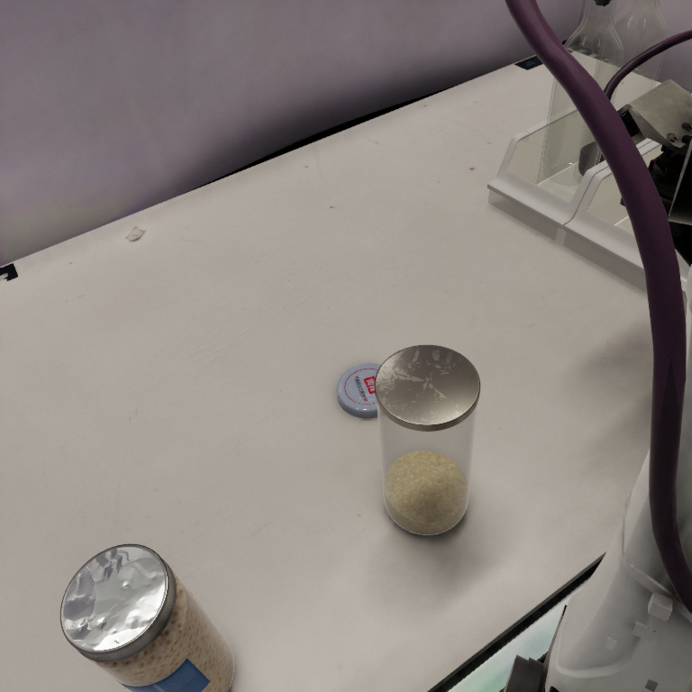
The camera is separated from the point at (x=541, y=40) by 14.0 centimeters.
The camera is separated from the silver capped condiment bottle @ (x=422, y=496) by 43.7 centimeters.
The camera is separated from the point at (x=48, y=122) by 73.9 centimeters.
